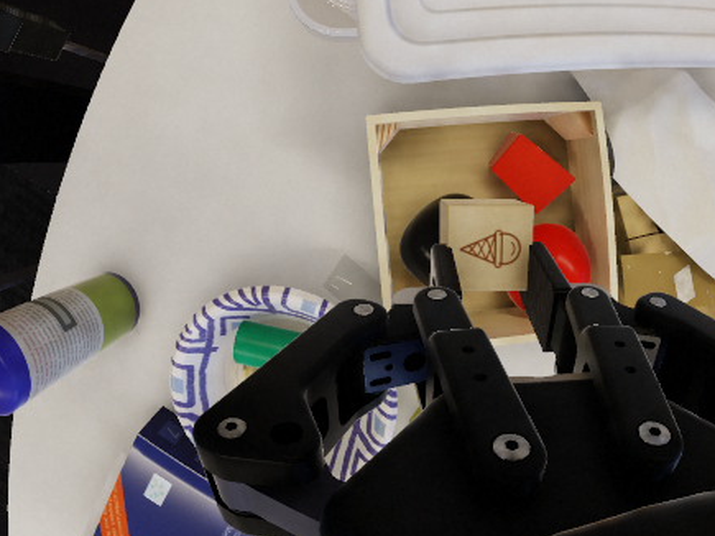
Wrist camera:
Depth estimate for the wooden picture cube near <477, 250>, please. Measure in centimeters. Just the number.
16

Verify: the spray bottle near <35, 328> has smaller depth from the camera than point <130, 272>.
Yes.

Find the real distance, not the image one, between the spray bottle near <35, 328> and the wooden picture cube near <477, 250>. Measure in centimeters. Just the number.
22

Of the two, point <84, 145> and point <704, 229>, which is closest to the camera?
point <704, 229>

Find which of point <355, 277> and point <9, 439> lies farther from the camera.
point <9, 439>

